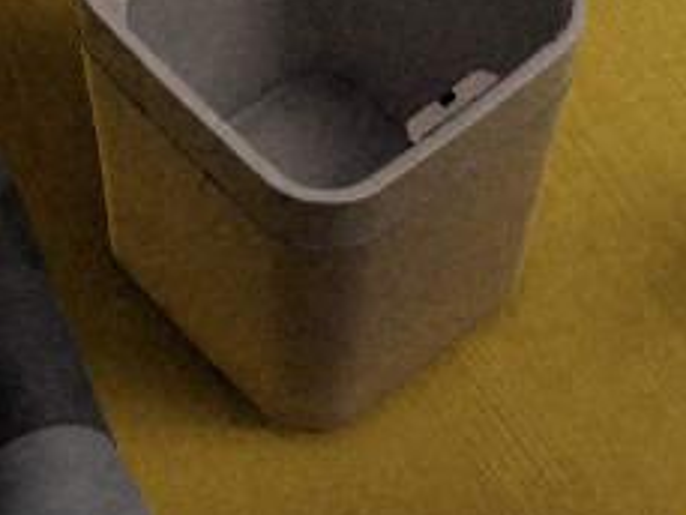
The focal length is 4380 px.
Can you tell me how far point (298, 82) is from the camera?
103.88 inches

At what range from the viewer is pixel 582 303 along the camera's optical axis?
8.467 feet

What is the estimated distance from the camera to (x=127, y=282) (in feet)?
8.442

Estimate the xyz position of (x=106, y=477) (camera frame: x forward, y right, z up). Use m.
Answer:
(2.127, -0.115, -0.107)

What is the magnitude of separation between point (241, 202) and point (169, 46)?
0.704ft

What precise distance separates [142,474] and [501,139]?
0.322m

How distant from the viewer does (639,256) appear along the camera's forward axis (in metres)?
2.598

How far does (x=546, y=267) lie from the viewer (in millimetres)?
2591

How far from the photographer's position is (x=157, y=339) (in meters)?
2.556

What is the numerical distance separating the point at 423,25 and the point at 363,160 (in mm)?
121

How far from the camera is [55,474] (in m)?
2.117

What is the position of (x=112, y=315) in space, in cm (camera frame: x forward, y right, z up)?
(256.2, -13.5, -3.4)

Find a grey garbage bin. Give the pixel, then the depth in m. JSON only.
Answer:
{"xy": [384, 193], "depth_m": 2.279}

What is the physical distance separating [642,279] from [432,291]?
0.627 ft

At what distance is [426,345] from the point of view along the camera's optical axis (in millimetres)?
2517
